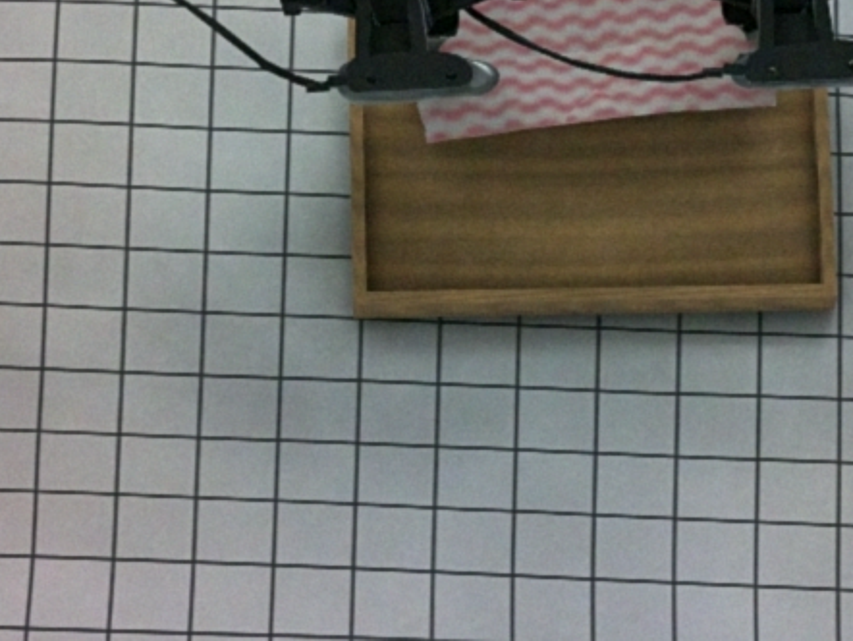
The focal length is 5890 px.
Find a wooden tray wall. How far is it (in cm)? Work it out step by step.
Pixel: (508, 298)
Edge pixels: (353, 305), (837, 296)
Apparent size = sqrt((837 - 353)^2 + (305 - 296)^2) = 484 px
True size ≈ 29.0 cm
Depth = focal length * true size / apparent size = 5890 * 29.0 / 484 = 352.9 cm
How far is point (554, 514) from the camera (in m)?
3.503
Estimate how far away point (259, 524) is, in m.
3.498
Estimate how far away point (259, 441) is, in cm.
351.6
